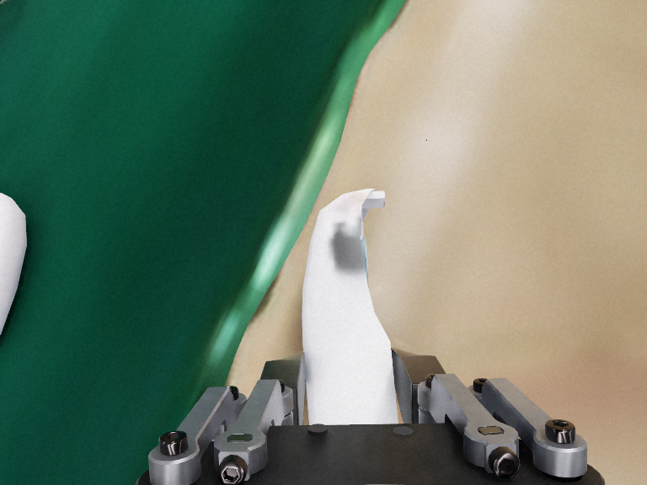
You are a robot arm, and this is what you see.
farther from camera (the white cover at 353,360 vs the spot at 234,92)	the spot at 234,92
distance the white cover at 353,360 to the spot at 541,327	108 mm
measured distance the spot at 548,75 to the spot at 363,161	105 mm
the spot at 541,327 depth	271 mm
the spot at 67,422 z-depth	277 mm
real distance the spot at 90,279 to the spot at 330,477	213 mm
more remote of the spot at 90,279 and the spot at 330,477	the spot at 90,279
